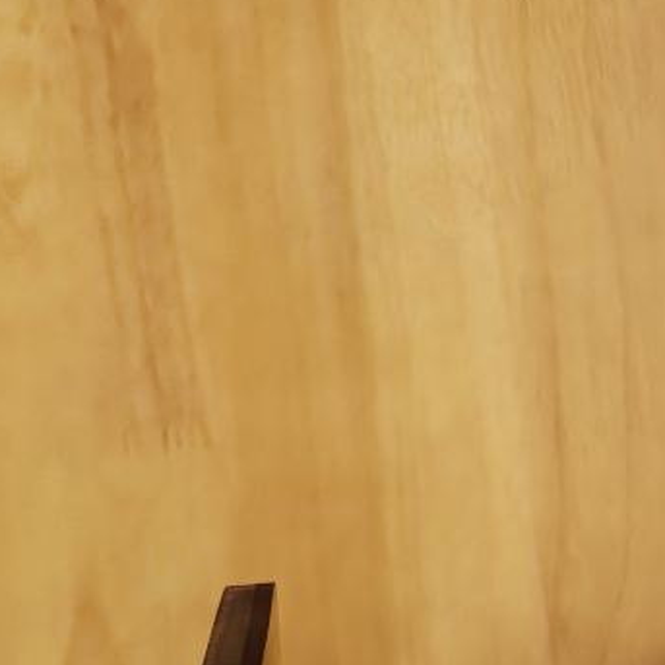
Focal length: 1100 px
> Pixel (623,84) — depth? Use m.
0.288 metres
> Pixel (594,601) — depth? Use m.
0.279 metres
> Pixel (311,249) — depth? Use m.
0.280 metres
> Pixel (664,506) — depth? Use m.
0.281 metres
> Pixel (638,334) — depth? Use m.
0.284 metres
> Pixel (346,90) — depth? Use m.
0.283 metres
